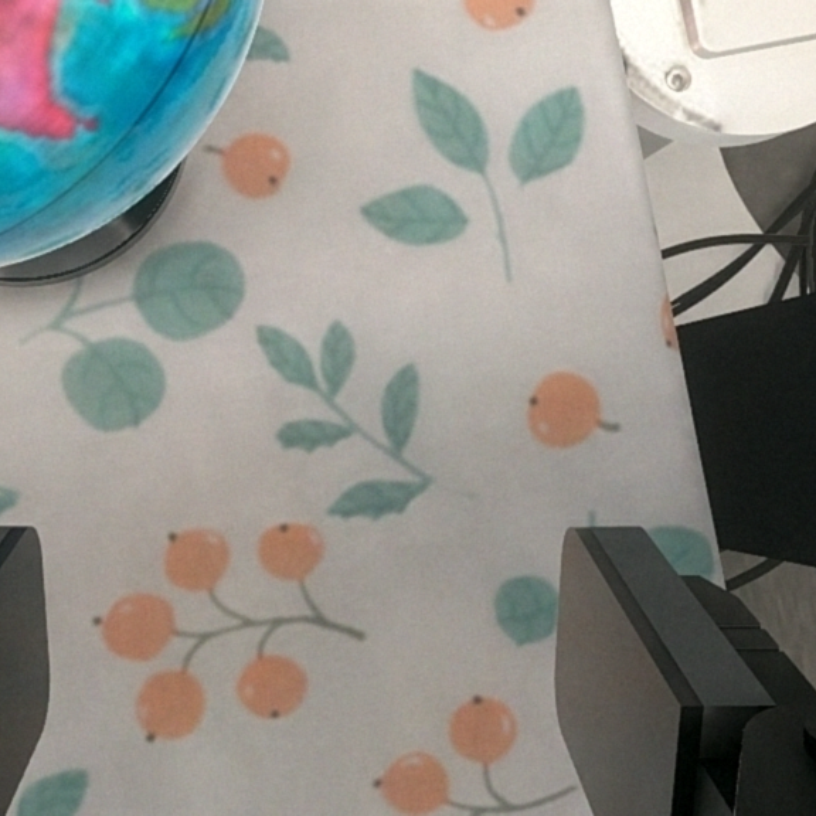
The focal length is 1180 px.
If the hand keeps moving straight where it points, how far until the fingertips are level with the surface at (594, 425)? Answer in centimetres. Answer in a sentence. The forward distance from the fingertips along the approach axis to the surface at (594, 425) is 26.4cm.
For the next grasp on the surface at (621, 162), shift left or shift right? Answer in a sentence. The side of the gripper that the surface at (621, 162) is on is the right.
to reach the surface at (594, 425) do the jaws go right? Yes
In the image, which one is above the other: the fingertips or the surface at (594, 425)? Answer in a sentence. In the image, the surface at (594, 425) is above the fingertips.
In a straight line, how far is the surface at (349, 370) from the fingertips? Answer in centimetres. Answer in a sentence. Right now, the surface at (349, 370) is 26.4cm from the gripper tips.
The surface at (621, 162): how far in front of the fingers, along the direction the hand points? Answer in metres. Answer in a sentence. The approach depth from the fingertips to the surface at (621, 162) is about 0.290m.
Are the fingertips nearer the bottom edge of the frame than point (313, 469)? Yes.
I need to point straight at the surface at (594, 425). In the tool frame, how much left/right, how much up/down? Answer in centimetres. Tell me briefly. You'd move 9.1cm right and 5.7cm down.
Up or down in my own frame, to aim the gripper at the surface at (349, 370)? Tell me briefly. The gripper should go down.
